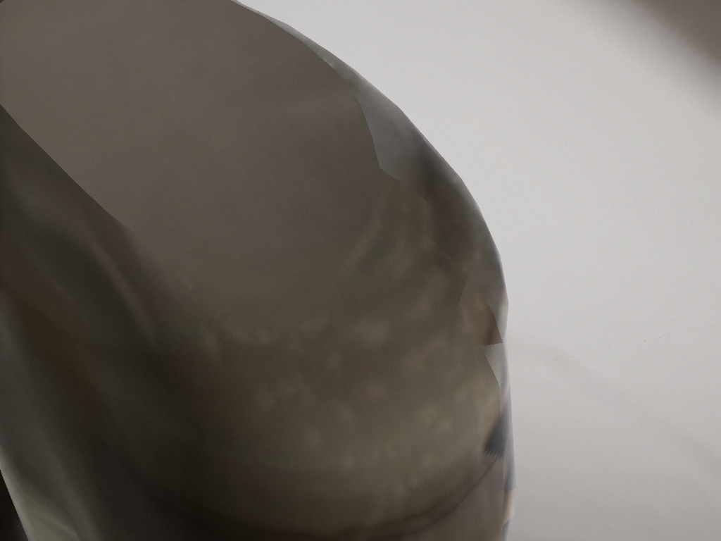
[INFO] lens-to-point at (298, 244) distance: 17 in
[INFO] depth to the point at (127, 525): 19 in
[INFO] the point at (582, 124) camera range: 28 in
